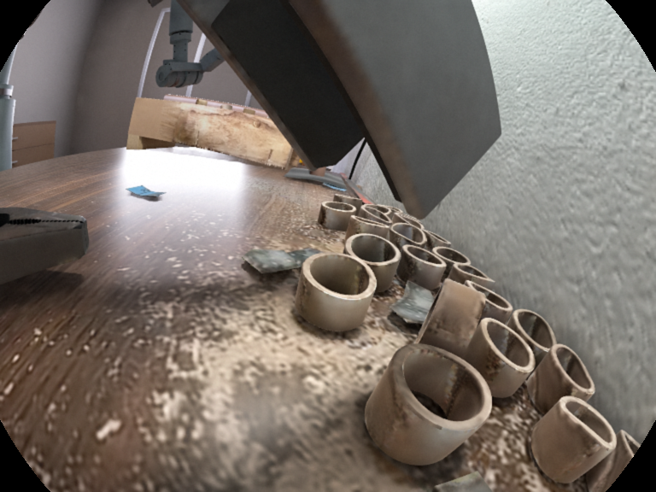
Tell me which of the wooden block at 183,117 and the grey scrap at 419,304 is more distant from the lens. The wooden block is deeper.
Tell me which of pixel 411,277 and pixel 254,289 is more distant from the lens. Pixel 411,277 is deeper.
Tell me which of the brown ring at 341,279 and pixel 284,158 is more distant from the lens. Pixel 284,158 is deeper.
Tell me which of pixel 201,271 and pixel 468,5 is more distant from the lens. Pixel 201,271 is deeper.
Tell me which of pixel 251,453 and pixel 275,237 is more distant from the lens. Pixel 275,237 is deeper.
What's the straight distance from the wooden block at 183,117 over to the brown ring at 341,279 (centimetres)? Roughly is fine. roughly 40 cm
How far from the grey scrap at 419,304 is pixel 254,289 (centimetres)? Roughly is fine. ~5 cm
